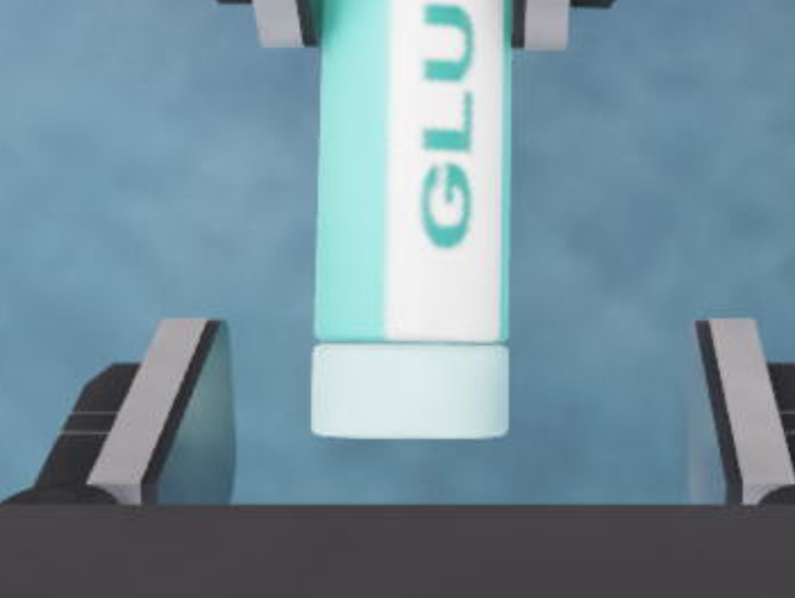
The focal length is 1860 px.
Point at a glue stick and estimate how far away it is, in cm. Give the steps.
Location: (428, 214)
Endpoints: (320, 91), (511, 94)
Span in the image = √((511 - 320)² + (94 - 91)²) = 191 px
True span ≈ 2.3 cm
Depth = focal length × true span / span in the image = 1860 × 2.3 / 191 = 22.4 cm
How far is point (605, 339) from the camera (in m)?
0.379
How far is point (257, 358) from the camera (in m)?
0.378
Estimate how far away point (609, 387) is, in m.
0.378
